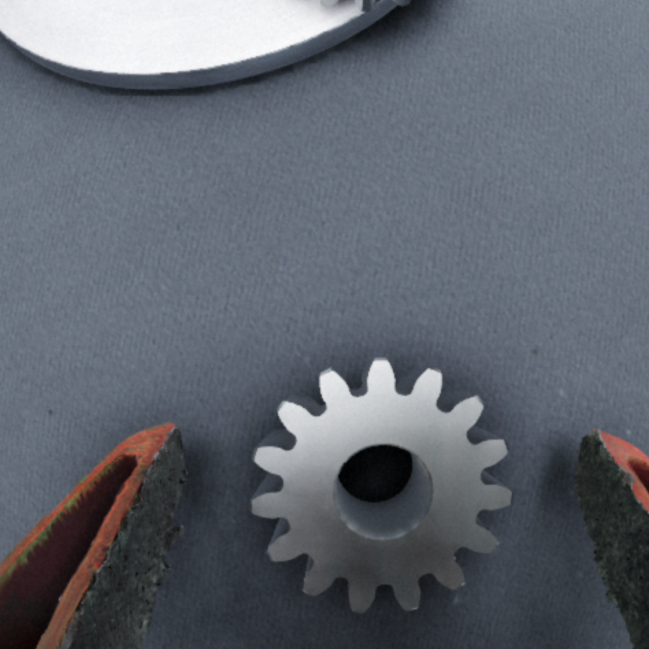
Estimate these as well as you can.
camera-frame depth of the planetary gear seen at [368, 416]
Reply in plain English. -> From the viewpoint of this photo, the planetary gear seen at [368, 416] is 9.1 centimeters away.
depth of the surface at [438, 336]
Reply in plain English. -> From the viewpoint of this photo, the surface at [438, 336] is 11.7 centimeters away.
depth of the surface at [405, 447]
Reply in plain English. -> From the viewpoint of this photo, the surface at [405, 447] is 9.1 centimeters away.
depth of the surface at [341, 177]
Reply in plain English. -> From the viewpoint of this photo, the surface at [341, 177] is 12.0 centimeters away.
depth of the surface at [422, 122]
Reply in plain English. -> From the viewpoint of this photo, the surface at [422, 122] is 12.0 centimeters away.
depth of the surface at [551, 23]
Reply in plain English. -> From the viewpoint of this photo, the surface at [551, 23] is 12.1 centimeters away.
